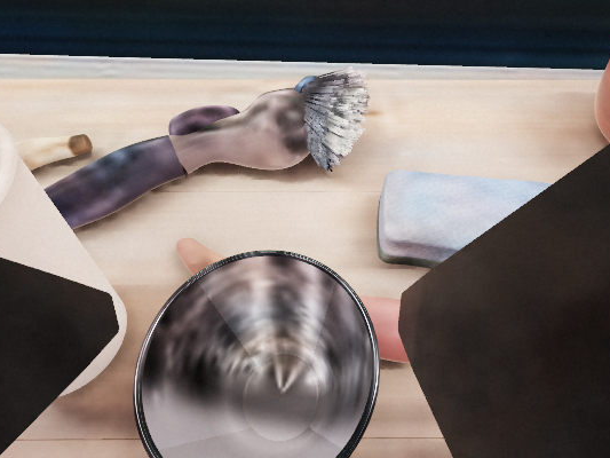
If I'm looking through this camera, how far away is the small steel cup at <204, 379>?
Approx. 12.4 centimetres.
How far back from the lens is the surface at <52, 234>?
Approx. 11.4 centimetres.
Find the depth of the yellow bananas at <41, 147>.
Approx. 24.4 centimetres.
Find the depth of the surface at <454, 180>.
Approx. 20.0 centimetres.
the depth at the surface at <65, 147>?
Approx. 24.7 centimetres.
What's the depth to the surface at <47, 435>?
Approx. 15.2 centimetres.
